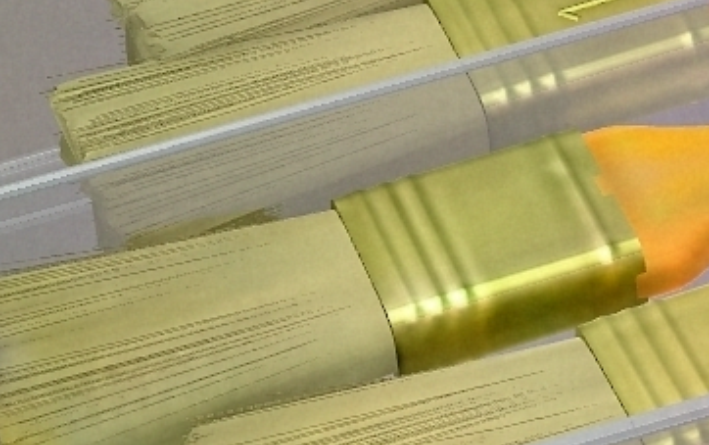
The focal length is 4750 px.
depth to pixel x=661, y=387: 18.0 inches
estimated depth of pixel x=175, y=404: 18.3 inches
viewer distance to pixel x=661, y=318: 18.3 inches
